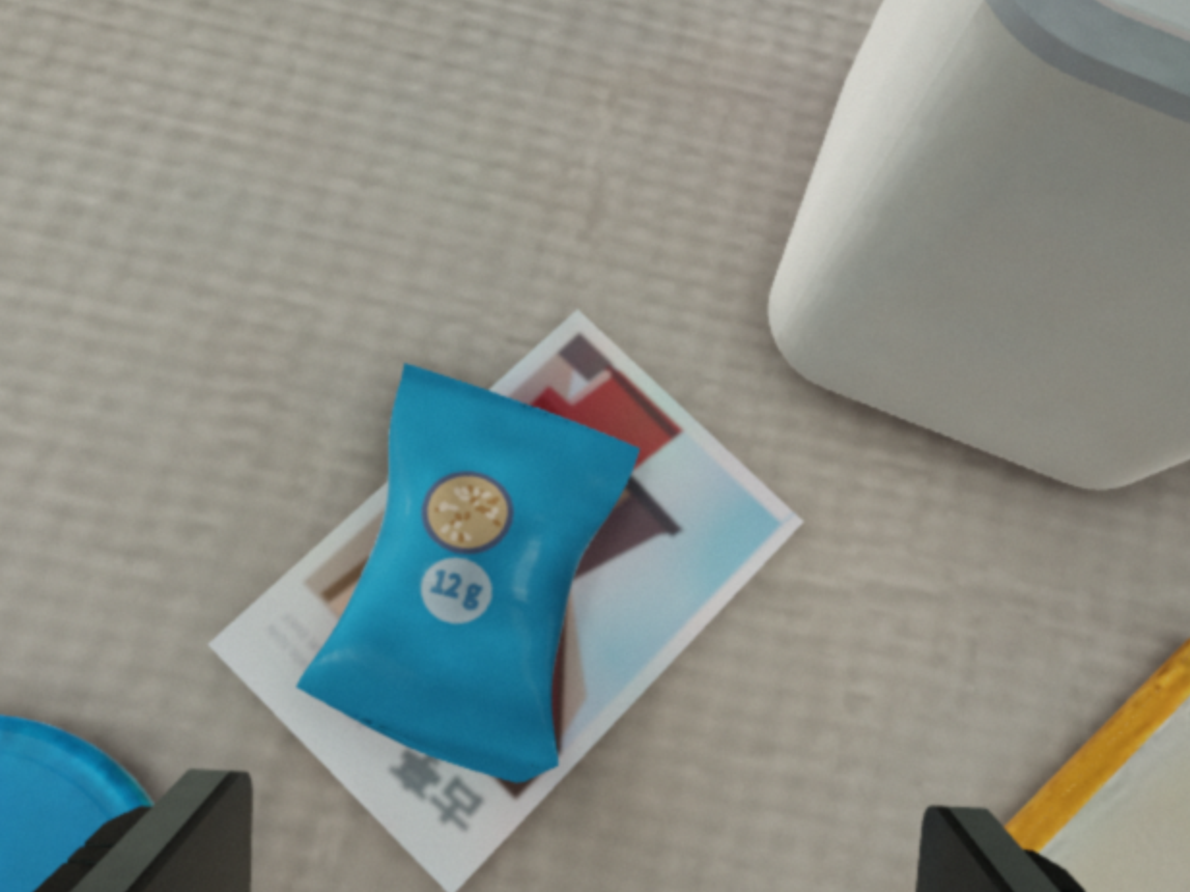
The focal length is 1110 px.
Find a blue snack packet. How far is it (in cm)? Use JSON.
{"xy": [431, 626], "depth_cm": 28.4}
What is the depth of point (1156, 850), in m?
0.308
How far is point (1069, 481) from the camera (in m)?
0.333
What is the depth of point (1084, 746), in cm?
31.7
